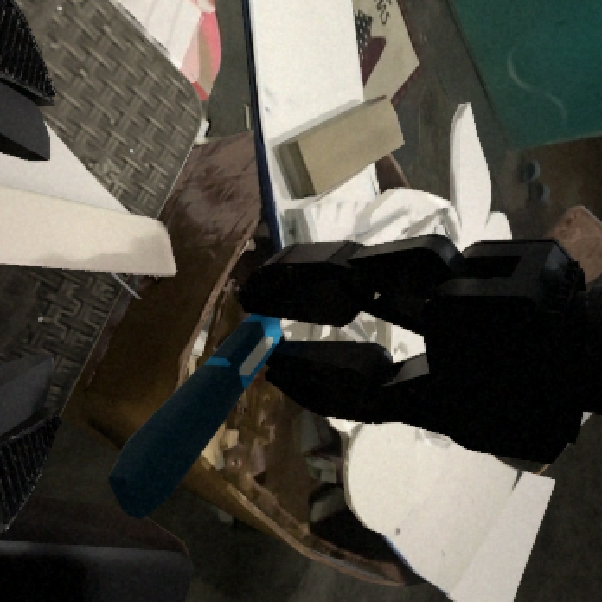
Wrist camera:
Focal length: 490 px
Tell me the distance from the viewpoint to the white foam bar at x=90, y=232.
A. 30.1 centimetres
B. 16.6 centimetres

A

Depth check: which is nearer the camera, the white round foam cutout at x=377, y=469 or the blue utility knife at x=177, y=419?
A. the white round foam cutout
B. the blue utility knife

B

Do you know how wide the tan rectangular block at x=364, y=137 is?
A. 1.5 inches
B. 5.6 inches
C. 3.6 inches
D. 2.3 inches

D

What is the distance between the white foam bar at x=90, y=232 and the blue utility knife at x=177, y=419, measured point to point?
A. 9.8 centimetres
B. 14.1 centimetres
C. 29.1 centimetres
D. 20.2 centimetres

B

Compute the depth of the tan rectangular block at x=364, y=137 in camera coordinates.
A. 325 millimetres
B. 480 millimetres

B

